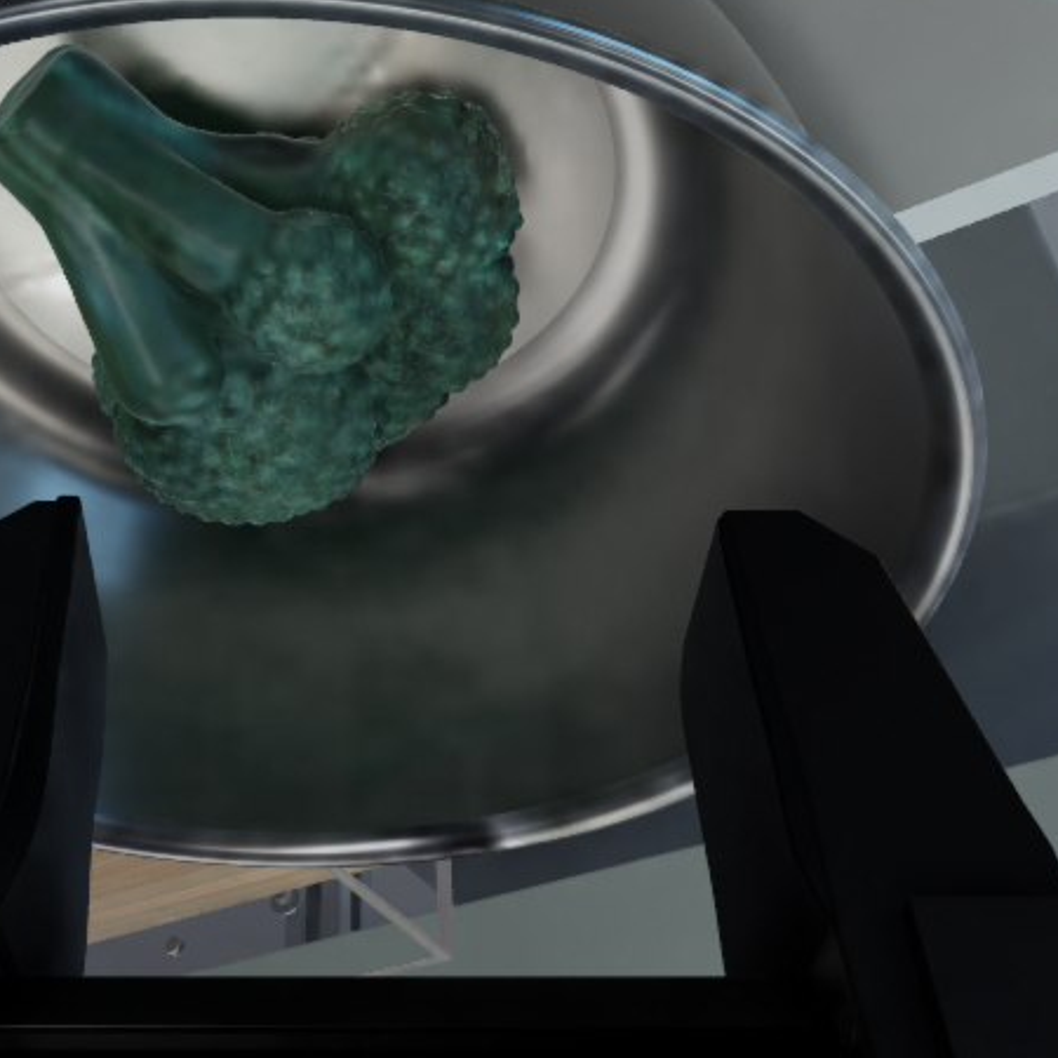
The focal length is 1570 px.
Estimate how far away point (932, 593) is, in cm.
13.8
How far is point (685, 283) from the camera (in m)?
0.173
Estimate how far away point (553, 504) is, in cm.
19.0
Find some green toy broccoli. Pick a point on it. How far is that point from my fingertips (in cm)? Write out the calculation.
Where the fingertips would meet: at (395, 577), depth ≈ 13.4 cm
Green toy broccoli: at (262, 344), depth ≈ 14.2 cm
Ahead = object depth − fingertip depth = 14.2 − 13.4 = 0.8 cm
Right of the fingertips ≈ -1.2 cm
Down from the fingertips ≈ -2.0 cm
Total distance = √(ahead² + right² + down²) = √(0.8² + (-1.2)² + (-2.0)²) = 2.5 cm
